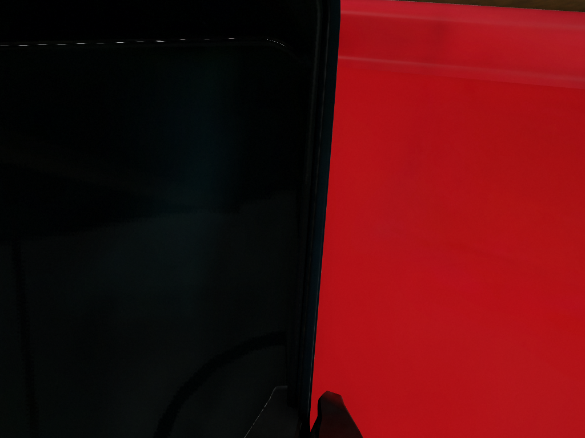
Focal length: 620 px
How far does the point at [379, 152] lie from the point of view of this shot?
The point at [379, 152] sits about 20.5 centimeters away.
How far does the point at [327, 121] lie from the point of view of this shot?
The point at [327, 121] sits about 9.2 centimeters away.
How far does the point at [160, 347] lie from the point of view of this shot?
The point at [160, 347] sits about 13.0 centimeters away.
